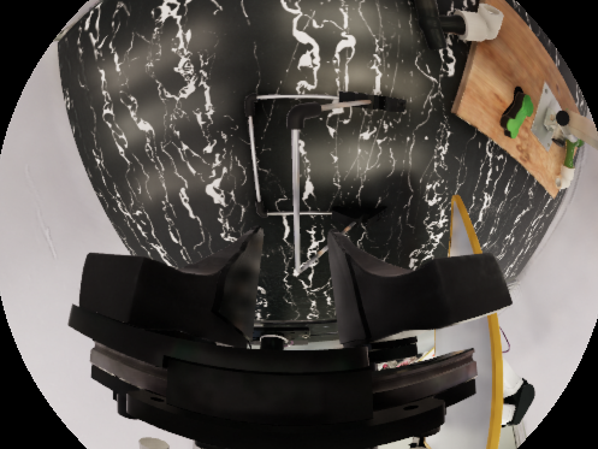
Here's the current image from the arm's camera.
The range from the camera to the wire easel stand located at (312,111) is 115 mm.
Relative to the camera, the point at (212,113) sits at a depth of 207 mm.
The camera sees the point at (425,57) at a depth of 159 mm.
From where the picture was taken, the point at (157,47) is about 146 mm away.
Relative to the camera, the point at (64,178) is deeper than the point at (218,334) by 140 mm.
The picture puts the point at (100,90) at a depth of 161 mm.
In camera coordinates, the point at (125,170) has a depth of 240 mm.
